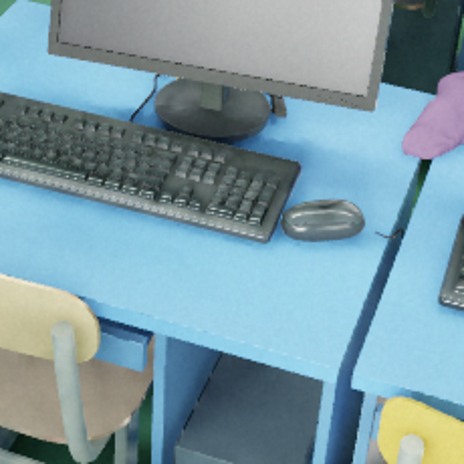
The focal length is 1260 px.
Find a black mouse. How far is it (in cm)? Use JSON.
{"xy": [297, 220], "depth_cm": 158.6}
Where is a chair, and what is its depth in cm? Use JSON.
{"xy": [3, 335], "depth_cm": 154.5}
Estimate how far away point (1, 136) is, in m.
1.69
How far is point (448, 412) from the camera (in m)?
1.40
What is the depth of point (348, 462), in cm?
193.0
